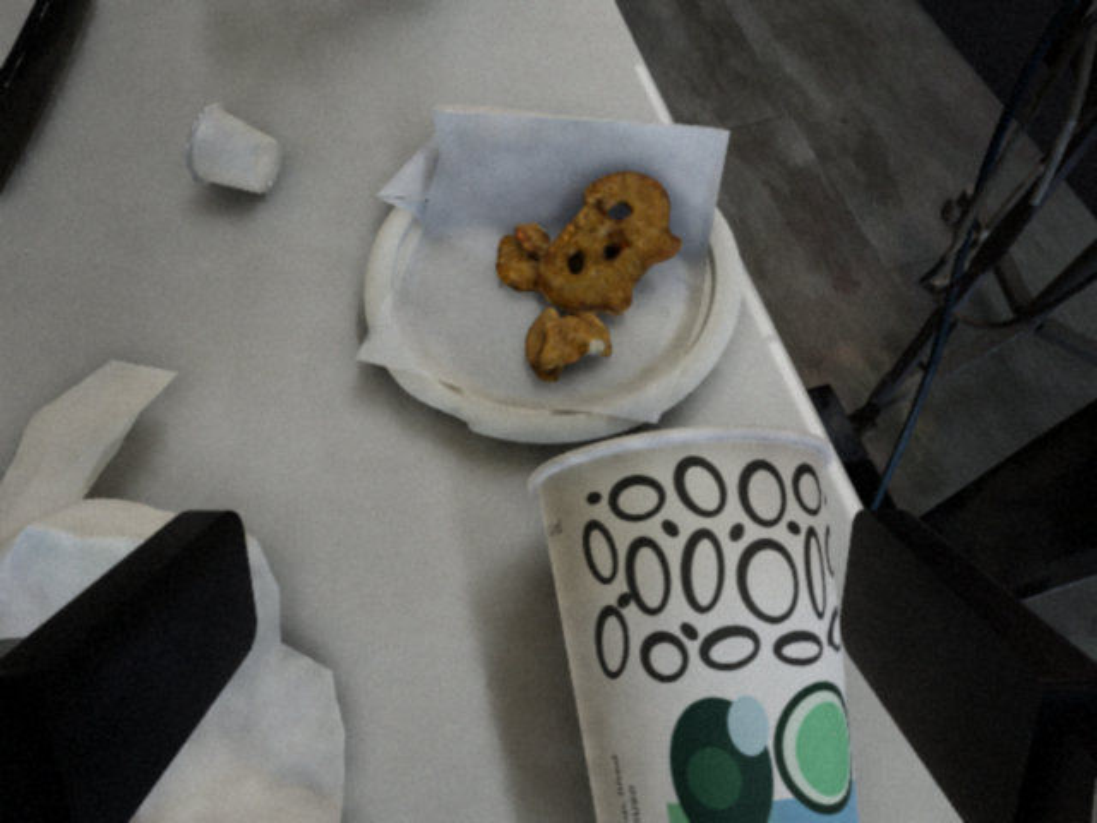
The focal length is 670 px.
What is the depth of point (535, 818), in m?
0.198
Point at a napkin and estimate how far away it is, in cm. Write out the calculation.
Location: (458, 280)
Edges: (520, 404), (560, 115)
Size in pixels = √((560 − 520)² + (404 − 115)²) = 292 px
Actual size ≈ 11.5 cm
Distance = focal length × actual size / size in pixels = 670 × 11.5 / 292 = 26.4 cm
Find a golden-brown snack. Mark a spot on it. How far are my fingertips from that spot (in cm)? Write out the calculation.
Where the fingertips would meet: pixel (544, 530), depth ≈ 10.9 cm
Golden-brown snack: pixel (648, 239), depth ≈ 26.1 cm
Ahead = object depth − fingertip depth = 26.1 − 10.9 = 15.2 cm
Right of the fingertips ≈ 4.0 cm
Down from the fingertips ≈ -8.6 cm
Distance = √(ahead² + right² + down²) = √(15.2² + 4.0² + (-8.6)²) = 17.9 cm
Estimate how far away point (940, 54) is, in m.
1.597
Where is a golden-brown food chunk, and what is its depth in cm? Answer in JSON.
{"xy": [537, 340], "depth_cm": 26.0}
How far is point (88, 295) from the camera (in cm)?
29.1
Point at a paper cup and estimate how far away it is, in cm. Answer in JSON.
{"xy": [737, 540], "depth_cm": 15.5}
